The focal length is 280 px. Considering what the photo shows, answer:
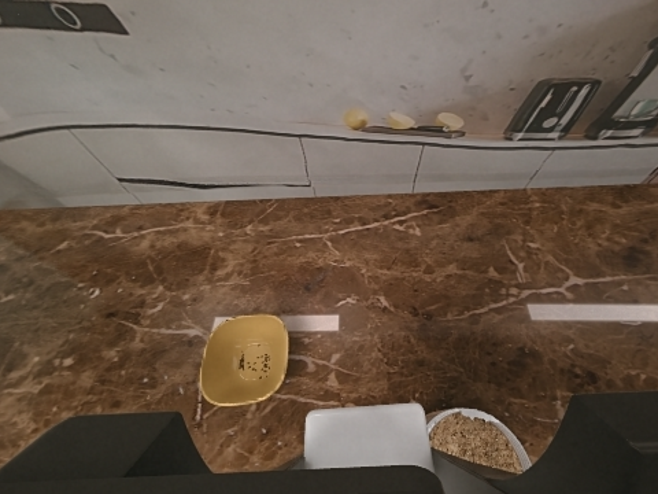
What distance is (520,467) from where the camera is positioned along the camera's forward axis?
20.2 cm

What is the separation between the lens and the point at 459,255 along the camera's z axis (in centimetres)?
38.2

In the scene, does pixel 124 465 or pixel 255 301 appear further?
pixel 255 301

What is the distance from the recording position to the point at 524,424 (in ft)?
0.879

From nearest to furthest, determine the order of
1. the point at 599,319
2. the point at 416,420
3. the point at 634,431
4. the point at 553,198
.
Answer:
the point at 634,431, the point at 416,420, the point at 599,319, the point at 553,198

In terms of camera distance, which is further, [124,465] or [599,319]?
[599,319]

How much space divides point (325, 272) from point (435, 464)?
0.968 feet

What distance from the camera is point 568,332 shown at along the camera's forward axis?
30.6 cm

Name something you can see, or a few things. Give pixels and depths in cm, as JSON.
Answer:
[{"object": "yellow bowl", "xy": [261, 346], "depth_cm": 35.2}]

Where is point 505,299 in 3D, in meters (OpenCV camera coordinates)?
(0.234, 0.070, 0.339)

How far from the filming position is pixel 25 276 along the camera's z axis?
0.469 metres

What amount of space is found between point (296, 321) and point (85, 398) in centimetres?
25.3

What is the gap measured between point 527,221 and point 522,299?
0.135 meters

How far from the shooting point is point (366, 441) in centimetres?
12.4

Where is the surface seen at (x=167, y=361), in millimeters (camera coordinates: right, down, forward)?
(-194, 141, 364)

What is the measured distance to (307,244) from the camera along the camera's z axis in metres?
0.429

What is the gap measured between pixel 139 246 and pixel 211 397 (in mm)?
292

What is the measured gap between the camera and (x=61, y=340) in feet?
1.317
